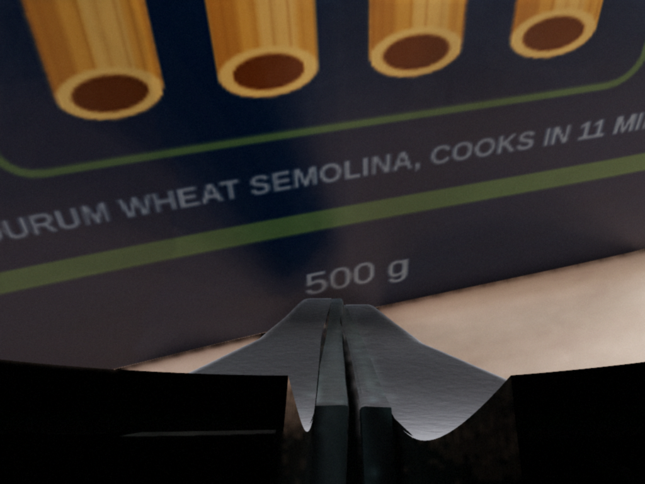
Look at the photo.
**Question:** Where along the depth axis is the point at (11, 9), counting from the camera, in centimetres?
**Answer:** Approx. 7.8 centimeters

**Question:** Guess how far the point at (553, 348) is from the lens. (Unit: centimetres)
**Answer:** Approx. 12.4 centimeters

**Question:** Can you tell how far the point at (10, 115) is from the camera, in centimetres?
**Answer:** Approx. 8.6 centimeters

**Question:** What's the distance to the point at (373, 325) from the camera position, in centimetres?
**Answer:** Approx. 8.9 centimeters

